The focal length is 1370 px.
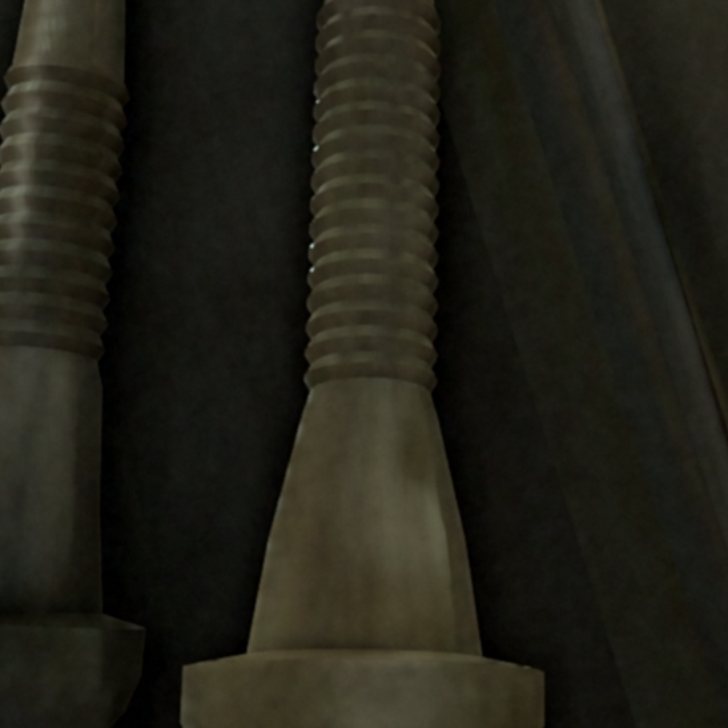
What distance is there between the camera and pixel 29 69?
116 millimetres

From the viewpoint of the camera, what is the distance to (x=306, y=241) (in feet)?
0.406

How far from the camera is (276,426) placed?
122 mm

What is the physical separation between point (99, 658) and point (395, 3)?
0.058 metres

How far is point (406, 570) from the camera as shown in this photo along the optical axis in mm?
99

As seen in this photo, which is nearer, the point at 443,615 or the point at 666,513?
the point at 443,615

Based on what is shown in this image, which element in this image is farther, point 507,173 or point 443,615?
point 507,173

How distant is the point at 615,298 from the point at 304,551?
0.177 ft

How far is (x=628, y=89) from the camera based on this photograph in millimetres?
131

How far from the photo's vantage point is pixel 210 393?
0.123 m

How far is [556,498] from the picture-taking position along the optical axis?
119 mm

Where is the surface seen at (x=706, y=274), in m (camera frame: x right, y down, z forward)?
(0.032, -0.008, 0.127)

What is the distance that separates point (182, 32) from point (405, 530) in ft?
0.176

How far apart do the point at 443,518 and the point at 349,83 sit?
0.036 meters

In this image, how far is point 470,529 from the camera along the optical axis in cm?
11.9

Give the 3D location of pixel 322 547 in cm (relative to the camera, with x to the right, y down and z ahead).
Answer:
(-0.3, 1.3, 10.0)
